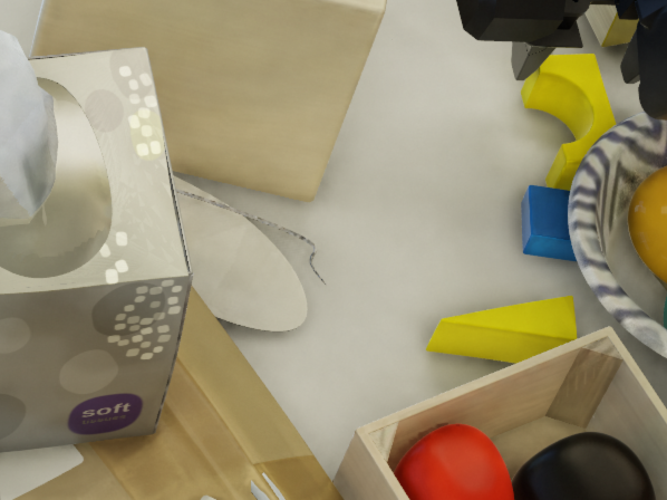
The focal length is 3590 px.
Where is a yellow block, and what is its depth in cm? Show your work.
Position in the image: (467, 337)
Opposite edges: (426, 348), (575, 324)
Size in the image = √((575 - 426)² + (348 - 324)²) = 151 px
True size ≈ 6.6 cm
Depth = focal length × true size / size in the image = 3590 × 6.6 / 151 = 156.9 cm
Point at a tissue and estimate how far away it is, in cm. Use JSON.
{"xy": [6, 169], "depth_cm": 134.8}
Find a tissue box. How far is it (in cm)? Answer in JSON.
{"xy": [81, 306], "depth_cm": 136.3}
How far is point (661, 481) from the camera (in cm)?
152.6
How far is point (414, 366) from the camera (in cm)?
157.5
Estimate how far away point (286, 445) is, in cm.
149.4
